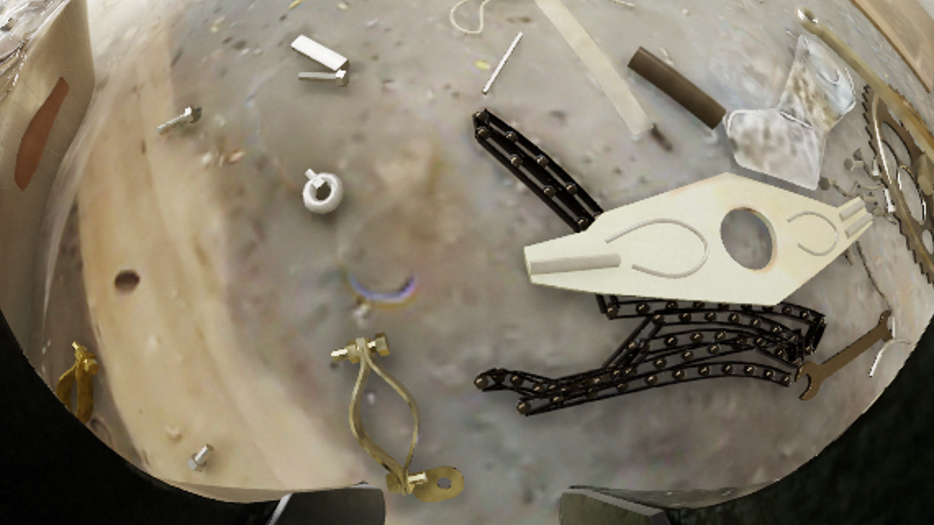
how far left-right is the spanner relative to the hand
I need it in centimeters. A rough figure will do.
right 24 cm

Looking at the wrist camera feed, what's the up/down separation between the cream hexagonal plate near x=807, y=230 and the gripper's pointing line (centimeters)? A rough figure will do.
up 5 cm

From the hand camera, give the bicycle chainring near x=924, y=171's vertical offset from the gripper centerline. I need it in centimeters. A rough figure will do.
up 10 cm

